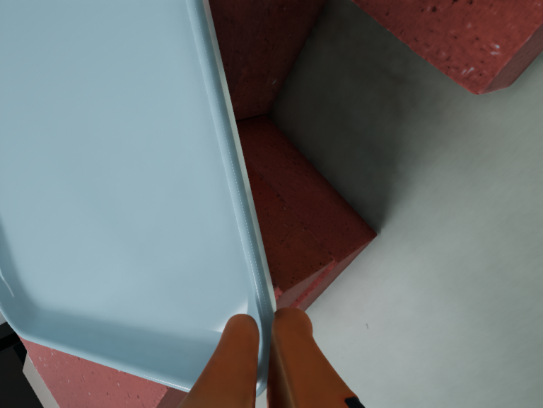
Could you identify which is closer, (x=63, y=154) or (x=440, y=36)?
(x=63, y=154)

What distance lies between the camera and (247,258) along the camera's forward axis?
0.11 m

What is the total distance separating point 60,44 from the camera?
16.3 centimetres

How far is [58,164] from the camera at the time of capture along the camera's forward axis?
0.19m

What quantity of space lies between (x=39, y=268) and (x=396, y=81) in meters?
0.22

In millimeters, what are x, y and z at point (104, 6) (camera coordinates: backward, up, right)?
(-142, 59, -50)

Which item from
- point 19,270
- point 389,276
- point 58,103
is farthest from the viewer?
point 389,276

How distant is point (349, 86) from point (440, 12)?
9.7 cm

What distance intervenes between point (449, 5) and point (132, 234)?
0.529ft

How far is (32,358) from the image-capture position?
0.39 metres

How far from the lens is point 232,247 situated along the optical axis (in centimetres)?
13.3

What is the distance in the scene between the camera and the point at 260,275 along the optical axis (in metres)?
0.11

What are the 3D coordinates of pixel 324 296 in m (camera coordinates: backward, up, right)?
(-0.364, -0.071, 0.041)

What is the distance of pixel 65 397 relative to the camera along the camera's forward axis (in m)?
0.36

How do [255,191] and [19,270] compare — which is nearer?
[19,270]

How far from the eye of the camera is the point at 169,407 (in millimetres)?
301

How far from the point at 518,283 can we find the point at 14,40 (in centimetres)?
27.4
